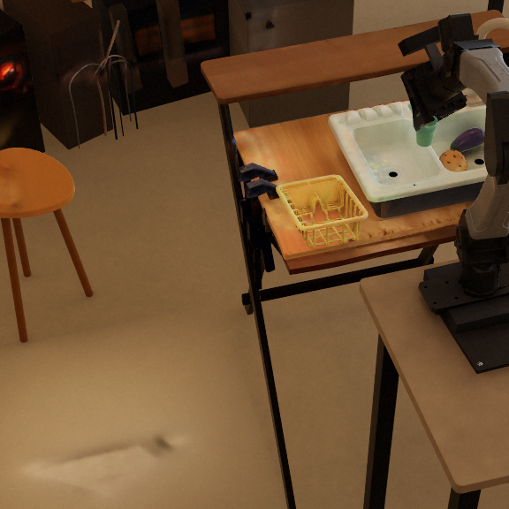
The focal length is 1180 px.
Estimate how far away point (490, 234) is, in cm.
195.0
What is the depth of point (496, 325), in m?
2.04
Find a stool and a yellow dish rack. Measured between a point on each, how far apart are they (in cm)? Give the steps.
Stool: at (0, 186), depth ≈ 284.6 cm
Yellow dish rack: at (295, 192), depth ≈ 225.6 cm
Offset across the image ≈ 65.3 cm
Depth offset = 284.6 − 225.6 = 59.0 cm
Total distance = √(offset across the image² + depth offset²) = √(65.3² + 59.0²) = 88.0 cm
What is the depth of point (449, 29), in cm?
201.1
